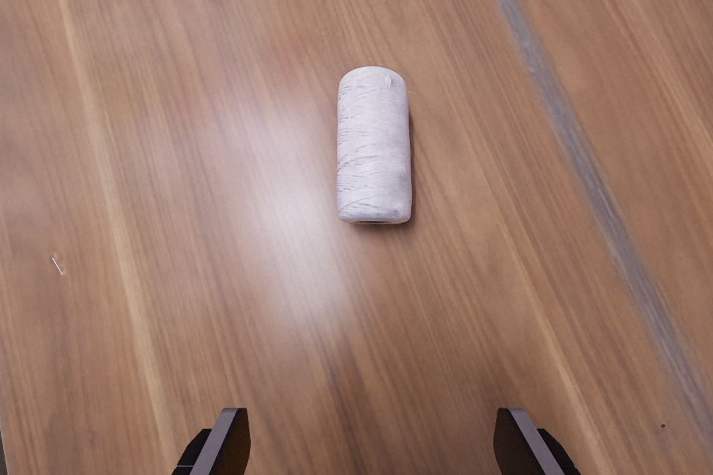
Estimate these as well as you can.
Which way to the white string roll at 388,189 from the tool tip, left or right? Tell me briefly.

Right for the white string roll.

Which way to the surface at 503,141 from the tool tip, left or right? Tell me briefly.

Right for the surface at 503,141.

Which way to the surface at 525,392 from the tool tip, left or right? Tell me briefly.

Right for the surface at 525,392.

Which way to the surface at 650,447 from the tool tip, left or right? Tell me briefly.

Right for the surface at 650,447.

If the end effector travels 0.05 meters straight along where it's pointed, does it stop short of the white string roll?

yep

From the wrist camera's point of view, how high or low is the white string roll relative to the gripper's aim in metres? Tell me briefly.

Around 0.067 meters up, I think.

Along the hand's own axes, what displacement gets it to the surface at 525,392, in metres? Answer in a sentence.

Shift 0.113 meters right, 0.077 meters down and 0.081 meters forward.

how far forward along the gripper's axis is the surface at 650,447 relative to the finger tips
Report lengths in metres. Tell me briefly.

Around 0.068 meters to go.

